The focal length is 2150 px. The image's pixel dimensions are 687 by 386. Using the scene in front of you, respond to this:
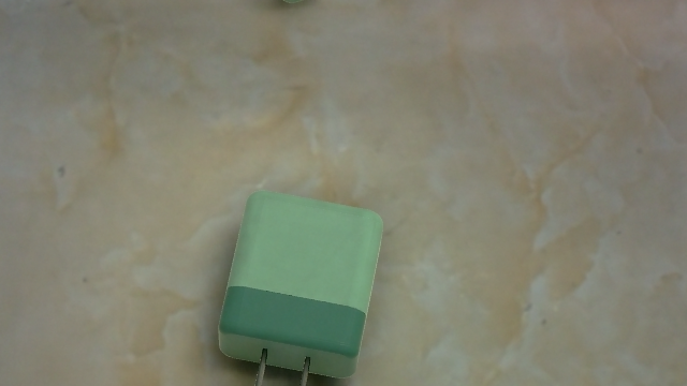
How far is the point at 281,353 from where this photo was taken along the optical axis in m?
0.623

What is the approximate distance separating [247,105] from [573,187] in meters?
0.105

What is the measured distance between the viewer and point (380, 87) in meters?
0.676

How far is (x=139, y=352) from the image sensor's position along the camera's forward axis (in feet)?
2.094

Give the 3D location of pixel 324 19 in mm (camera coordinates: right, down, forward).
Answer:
(-6, -55, 685)

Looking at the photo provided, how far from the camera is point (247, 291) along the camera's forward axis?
61.8 centimetres

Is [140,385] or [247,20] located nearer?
[140,385]

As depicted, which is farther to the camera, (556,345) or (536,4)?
(536,4)

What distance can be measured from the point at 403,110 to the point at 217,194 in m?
0.065

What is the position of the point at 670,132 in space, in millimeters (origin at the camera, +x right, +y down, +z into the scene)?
(103, -19, 674)

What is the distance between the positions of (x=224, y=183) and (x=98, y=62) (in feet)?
0.189

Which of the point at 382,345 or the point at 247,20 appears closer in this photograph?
the point at 382,345

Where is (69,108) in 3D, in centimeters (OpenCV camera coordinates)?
(-8.5, -2.6, 66.9)

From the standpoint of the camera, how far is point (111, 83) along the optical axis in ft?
2.207

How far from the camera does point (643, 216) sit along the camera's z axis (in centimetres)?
66.2

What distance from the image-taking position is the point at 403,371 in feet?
2.097

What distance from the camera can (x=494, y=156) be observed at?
0.668 meters

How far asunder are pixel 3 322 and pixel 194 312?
0.057 metres

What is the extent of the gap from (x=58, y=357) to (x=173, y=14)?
0.119m

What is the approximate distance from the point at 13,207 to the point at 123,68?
5.8 centimetres

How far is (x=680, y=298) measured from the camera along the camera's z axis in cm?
65.2
